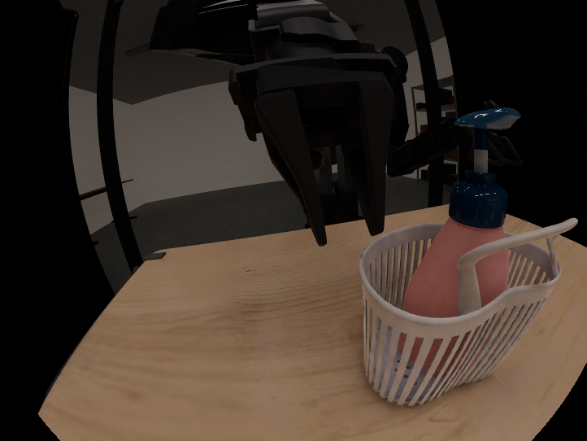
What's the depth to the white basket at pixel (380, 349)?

around 98 mm

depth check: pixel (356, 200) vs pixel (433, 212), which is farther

pixel (356, 200)

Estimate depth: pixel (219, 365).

around 155 mm

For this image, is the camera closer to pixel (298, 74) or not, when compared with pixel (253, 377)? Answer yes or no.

yes

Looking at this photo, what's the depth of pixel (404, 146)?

around 633 mm

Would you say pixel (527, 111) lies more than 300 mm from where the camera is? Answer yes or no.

yes

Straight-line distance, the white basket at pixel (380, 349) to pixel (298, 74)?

around 150 mm

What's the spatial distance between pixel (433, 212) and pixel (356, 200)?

around 393 mm

